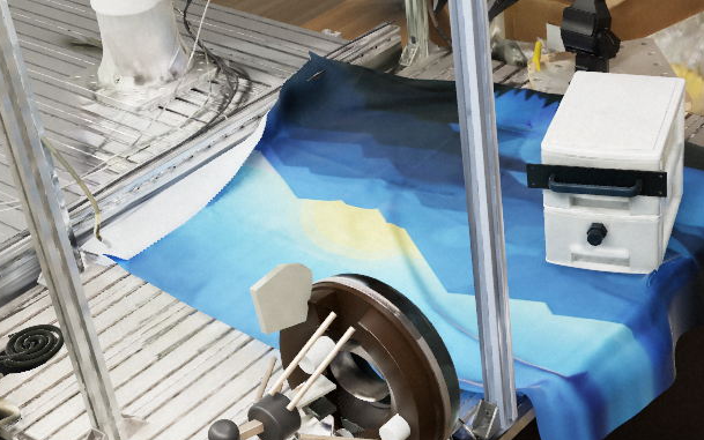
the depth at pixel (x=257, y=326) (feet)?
6.5
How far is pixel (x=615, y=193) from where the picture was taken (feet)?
6.2
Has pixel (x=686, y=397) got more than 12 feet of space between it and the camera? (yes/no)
no
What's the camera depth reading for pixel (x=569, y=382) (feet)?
5.9
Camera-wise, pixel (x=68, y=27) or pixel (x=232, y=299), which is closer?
pixel (x=232, y=299)
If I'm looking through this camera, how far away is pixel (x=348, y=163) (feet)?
7.7
